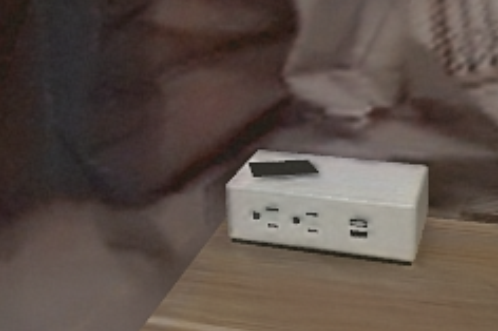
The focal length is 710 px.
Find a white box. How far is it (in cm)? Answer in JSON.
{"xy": [372, 220], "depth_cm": 49.5}
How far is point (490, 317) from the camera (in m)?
0.44
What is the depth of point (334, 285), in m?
0.48
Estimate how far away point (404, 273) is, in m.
0.49
